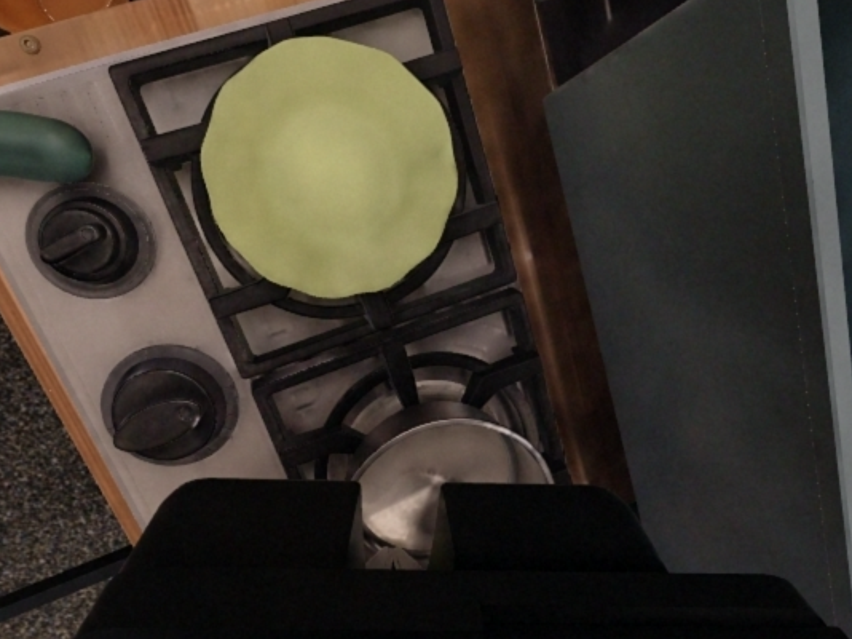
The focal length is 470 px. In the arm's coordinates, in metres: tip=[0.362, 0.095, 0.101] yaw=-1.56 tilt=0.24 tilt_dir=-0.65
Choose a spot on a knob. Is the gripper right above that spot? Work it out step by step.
Knob: at (91, 250)
Spot straight below the gripper: (369, 447)
Error right in the image: about -0.111 m
Error up in the image: about 0.087 m
Image right, in the arm's axes = (cos(yaw), sin(yaw)) = (cos(-1.56), sin(-1.56)) = (0.011, -1.000)
Image up, in the arm's axes = (-sin(yaw), cos(yaw)) = (1.000, 0.011)
Move = error right * image right + error up * image up = -0.111 * (0.011, -1.000) + 0.087 * (1.000, 0.011) = (0.086, 0.112) m
New position = tip + move = (0.362, 0.095) + (0.086, 0.112) = (0.448, 0.207) m
Distance to move = sqrt(0.086^2 + 0.112^2) = 0.141 m
Lined up (within 0.02 m)? 0.141 >= 0.02, so no
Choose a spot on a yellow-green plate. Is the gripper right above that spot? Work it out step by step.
Yellow-green plate: at (284, 149)
Spot straight below the gripper: (369, 447)
Error right in the image: about -0.036 m
Error up in the image: about 0.128 m
Image right, in the arm's axes = (cos(yaw), sin(yaw)) = (cos(-1.56), sin(-1.56)) = (0.011, -1.000)
Image up, in the arm's axes = (-sin(yaw), cos(yaw)) = (1.000, 0.011)
Move = error right * image right + error up * image up = -0.036 * (0.011, -1.000) + 0.128 * (1.000, 0.011) = (0.128, 0.037) m
New position = tip + move = (0.362, 0.095) + (0.128, 0.037) = (0.490, 0.132) m
Distance to move = sqrt(0.128^2 + 0.037^2) = 0.133 m
Lined up (within 0.02 m)? 0.133 >= 0.02, so no
